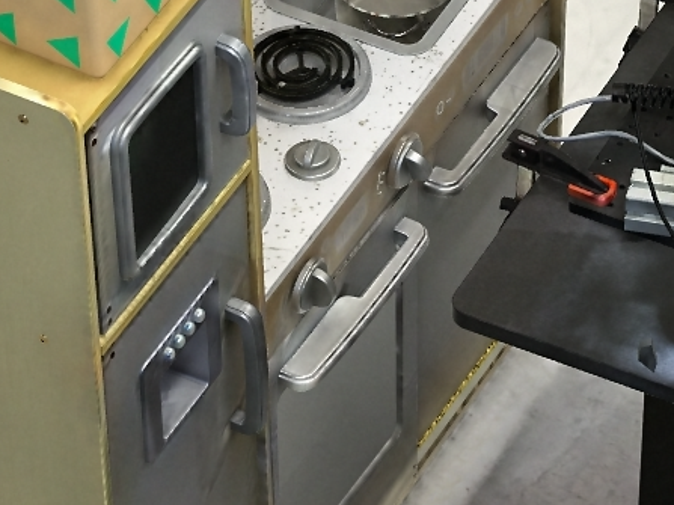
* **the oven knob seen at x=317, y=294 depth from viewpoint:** 395 cm
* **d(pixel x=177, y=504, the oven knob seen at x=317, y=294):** 25 cm
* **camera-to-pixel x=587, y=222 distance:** 373 cm
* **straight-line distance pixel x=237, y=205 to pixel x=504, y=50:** 58 cm
